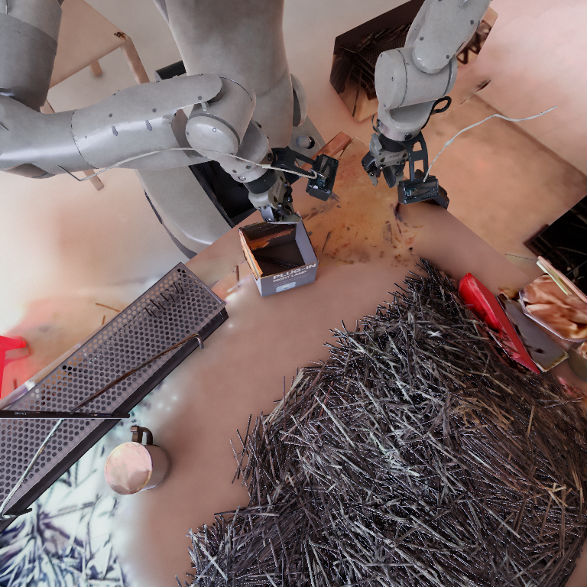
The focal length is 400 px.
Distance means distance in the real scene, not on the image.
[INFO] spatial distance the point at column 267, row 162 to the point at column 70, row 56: 119.1 cm
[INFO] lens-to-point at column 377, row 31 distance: 171.8 cm
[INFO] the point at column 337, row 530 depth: 70.9 cm
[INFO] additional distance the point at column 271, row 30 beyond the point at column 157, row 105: 25.5 cm
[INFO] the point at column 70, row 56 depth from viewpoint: 135.5 cm
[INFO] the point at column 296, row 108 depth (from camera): 101.5 cm
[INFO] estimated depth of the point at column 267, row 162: 60.8 cm
